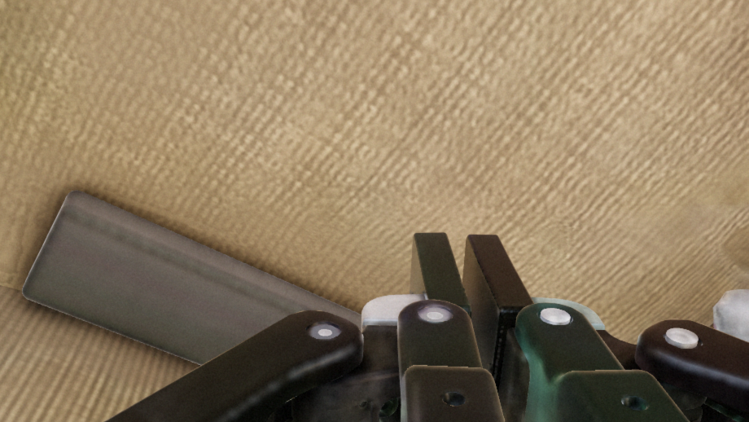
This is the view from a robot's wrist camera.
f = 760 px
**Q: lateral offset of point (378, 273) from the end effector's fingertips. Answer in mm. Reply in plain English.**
Something like 8 mm left.

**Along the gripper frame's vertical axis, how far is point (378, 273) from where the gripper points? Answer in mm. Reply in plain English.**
You'd move 65 mm down.

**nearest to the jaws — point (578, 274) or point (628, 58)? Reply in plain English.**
My pick is point (628, 58).

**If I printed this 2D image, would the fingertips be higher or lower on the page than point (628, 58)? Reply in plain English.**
In the 2D image, the fingertips appear lower than point (628, 58).

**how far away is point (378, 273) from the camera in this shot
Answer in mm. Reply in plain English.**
Estimated at 322 mm.

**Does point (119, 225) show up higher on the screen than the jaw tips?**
Yes.

